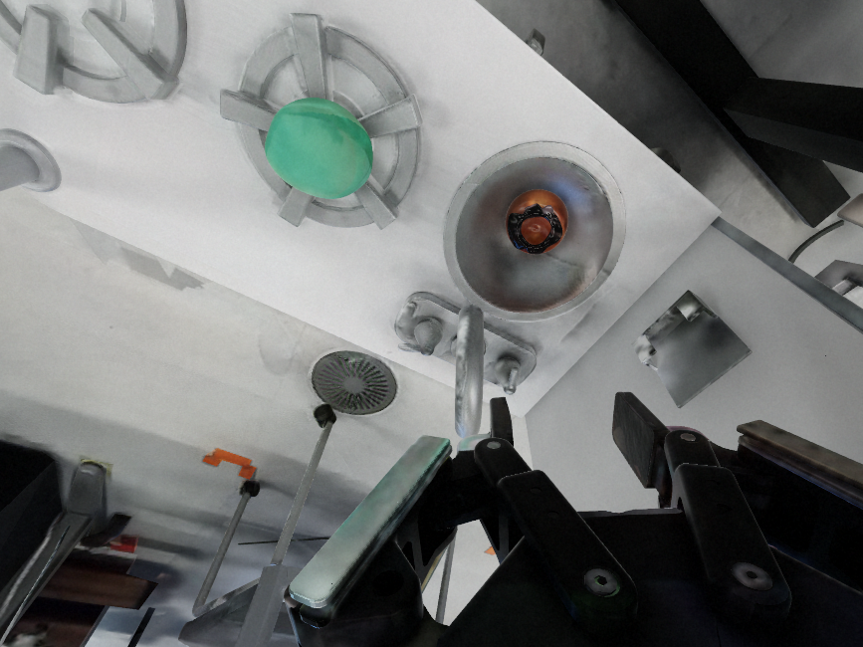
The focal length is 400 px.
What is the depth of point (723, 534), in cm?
7.7
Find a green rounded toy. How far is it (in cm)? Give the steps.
Location: (302, 144)
Edge pixels: (286, 182), (353, 115)
Apparent size = sqrt((353 - 286)^2 + (182 - 115)^2) = 95 px
Real size: about 6.2 cm
Depth = focal length * real size / apparent size = 400 * 6.2 / 95 = 26.1 cm
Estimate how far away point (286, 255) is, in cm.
36.8
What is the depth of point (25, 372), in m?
1.00
